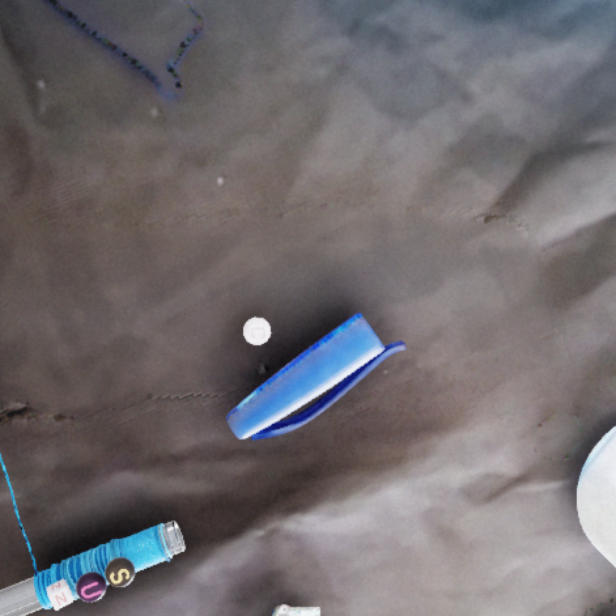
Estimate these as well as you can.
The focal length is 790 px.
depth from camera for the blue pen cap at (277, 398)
Roughly 192 millimeters.
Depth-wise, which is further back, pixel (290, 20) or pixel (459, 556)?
Pixel (459, 556).
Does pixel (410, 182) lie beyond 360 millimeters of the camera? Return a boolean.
False
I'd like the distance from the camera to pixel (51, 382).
Roughly 192 millimeters.
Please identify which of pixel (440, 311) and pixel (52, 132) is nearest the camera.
Pixel (52, 132).
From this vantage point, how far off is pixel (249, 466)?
Roughly 208 millimeters.
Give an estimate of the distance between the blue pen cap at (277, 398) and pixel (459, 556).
Roughly 79 millimeters.
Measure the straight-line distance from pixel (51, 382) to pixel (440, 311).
Roughly 100 millimeters.
